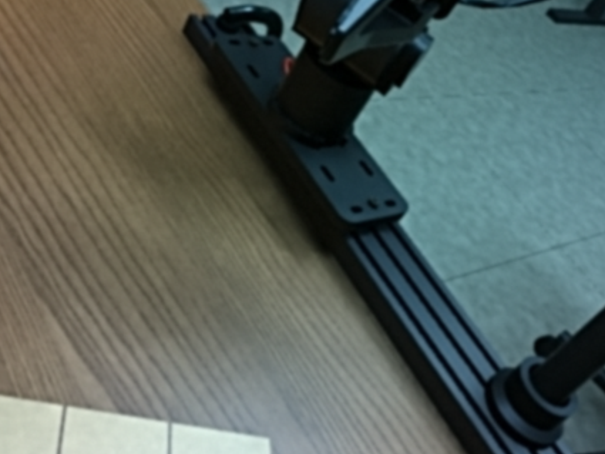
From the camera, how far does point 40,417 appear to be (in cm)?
36.6

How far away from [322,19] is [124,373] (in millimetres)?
247

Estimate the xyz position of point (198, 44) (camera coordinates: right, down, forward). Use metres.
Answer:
(-0.088, -0.155, 0.673)

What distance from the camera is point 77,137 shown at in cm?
54.6

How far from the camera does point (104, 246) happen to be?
1.619 feet

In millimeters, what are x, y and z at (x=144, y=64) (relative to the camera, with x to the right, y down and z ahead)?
(-127, -130, 636)

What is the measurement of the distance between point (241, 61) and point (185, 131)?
72 millimetres

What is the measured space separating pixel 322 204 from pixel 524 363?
0.547 feet

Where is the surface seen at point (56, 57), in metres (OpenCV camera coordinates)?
(-0.184, -0.127, 0.592)

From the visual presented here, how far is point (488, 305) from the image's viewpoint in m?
1.89

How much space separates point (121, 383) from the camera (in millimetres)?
437

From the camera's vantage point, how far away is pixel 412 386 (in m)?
0.53

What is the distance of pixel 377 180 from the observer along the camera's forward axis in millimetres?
598

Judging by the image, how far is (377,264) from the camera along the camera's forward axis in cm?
56.6

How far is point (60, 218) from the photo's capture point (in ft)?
1.61
